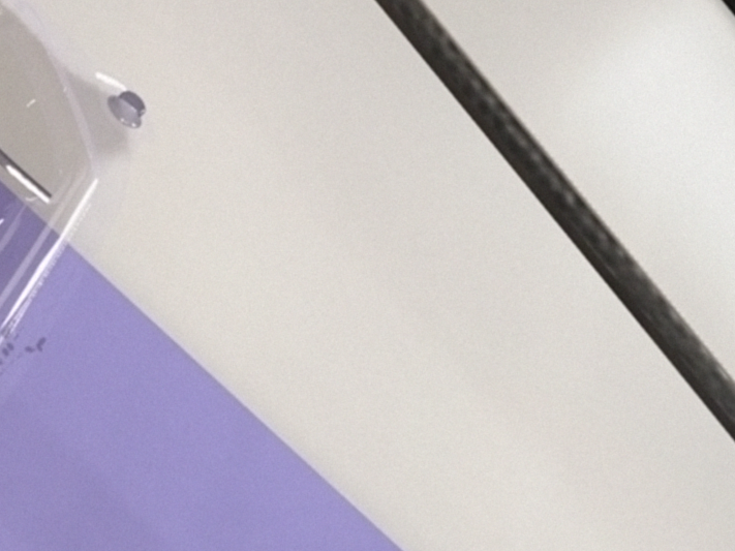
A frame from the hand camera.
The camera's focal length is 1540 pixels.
Along the camera's viewing axis, point (358, 144) is 41.6 centimetres out.
The range from the camera to point (196, 376) is 34.1 centimetres.
The estimated distance from point (196, 376) to point (358, 144) is 10.1 centimetres.
The picture puts point (328, 30) at a depth of 43.1 centimetres.
From where the picture was taken, point (190, 350) is about 34.7 centimetres away.
The distance between the lens and point (121, 12) is 38.4 centimetres.
